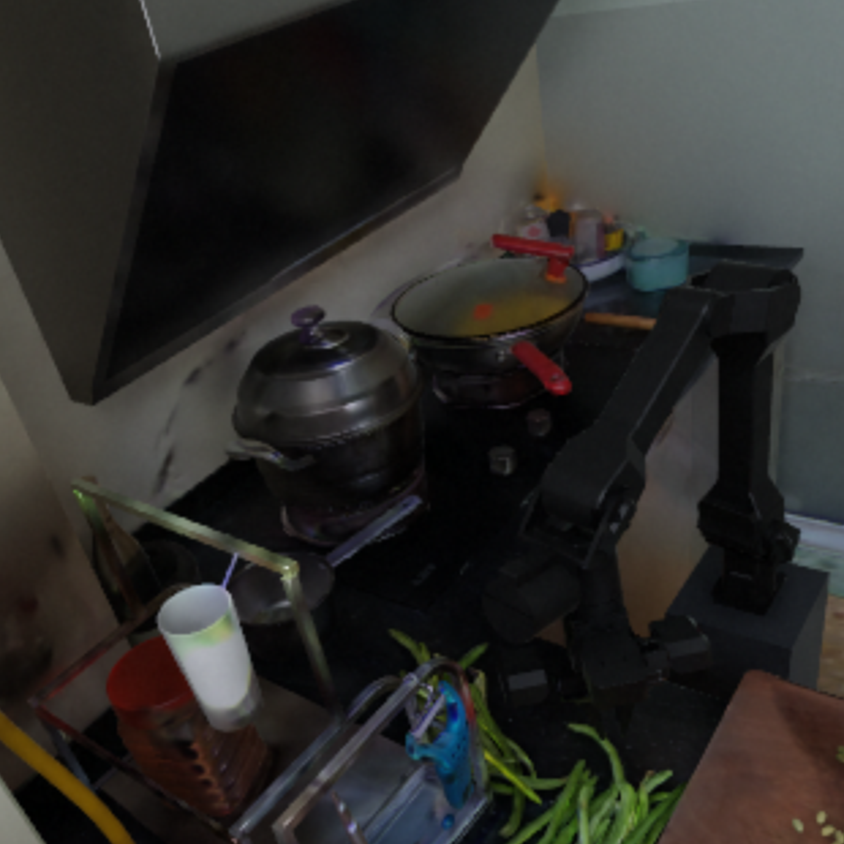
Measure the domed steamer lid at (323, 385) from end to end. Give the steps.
Real size ~ 21.6 cm
Endpoints: (250, 361), (399, 410)
Apparent size = sqrt((399 - 250)**2 + (410 - 361)**2) = 157 px
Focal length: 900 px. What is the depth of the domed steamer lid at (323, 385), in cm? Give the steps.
Depth = focal length * real size / apparent size = 900 * 21.6 / 157 = 123.8 cm
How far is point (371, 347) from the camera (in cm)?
117.8
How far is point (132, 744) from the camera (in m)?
0.863
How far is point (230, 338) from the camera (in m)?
1.400
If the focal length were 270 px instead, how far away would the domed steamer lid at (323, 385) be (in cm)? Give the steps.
Depth = focal length * real size / apparent size = 270 * 21.6 / 157 = 37.1 cm
